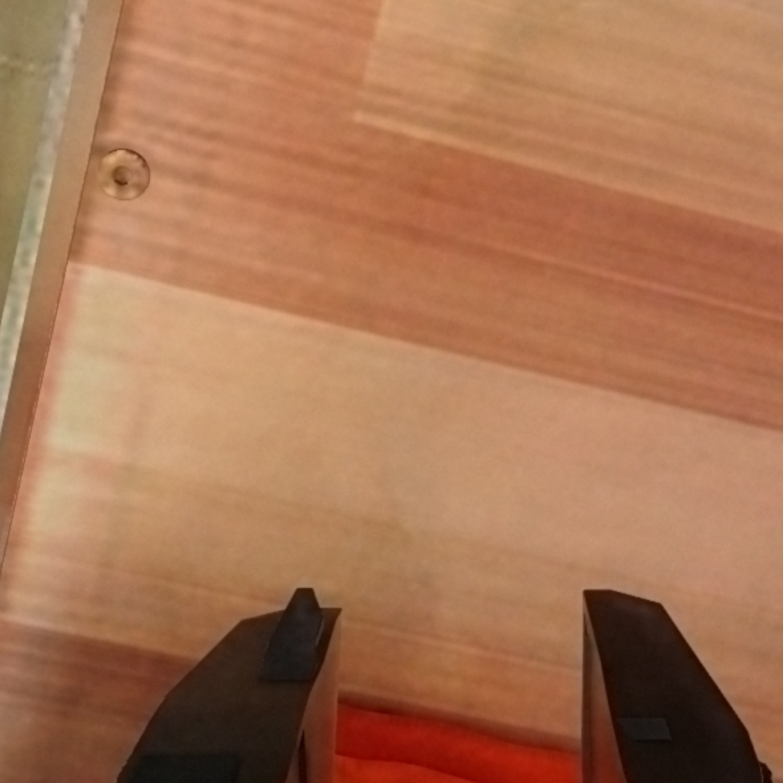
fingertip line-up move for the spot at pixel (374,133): 0.01 metres to the left, 0.06 metres up.
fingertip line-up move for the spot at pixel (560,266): 0.01 metres to the right, 0.04 metres up.
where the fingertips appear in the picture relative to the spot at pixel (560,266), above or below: Below.
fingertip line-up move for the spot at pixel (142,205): 0.05 metres to the left, 0.05 metres up.
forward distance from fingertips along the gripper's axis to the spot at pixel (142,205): 0.04 metres.
